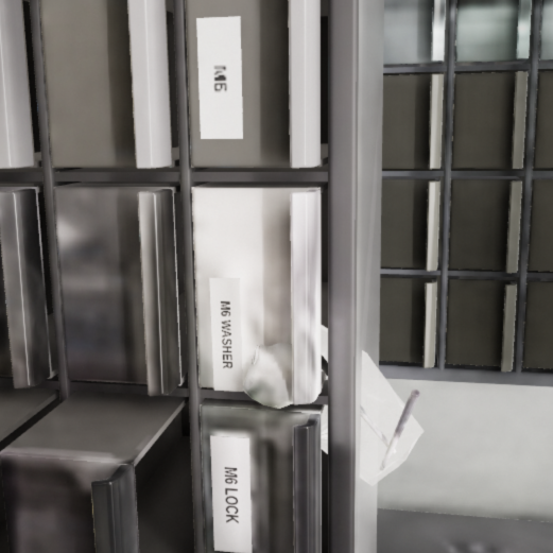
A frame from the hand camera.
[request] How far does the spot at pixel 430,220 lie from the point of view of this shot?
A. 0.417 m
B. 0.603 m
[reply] A. 0.417 m
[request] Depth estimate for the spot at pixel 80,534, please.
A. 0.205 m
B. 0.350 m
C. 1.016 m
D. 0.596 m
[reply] A. 0.205 m
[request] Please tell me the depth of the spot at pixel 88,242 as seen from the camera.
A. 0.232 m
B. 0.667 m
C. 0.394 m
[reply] A. 0.232 m
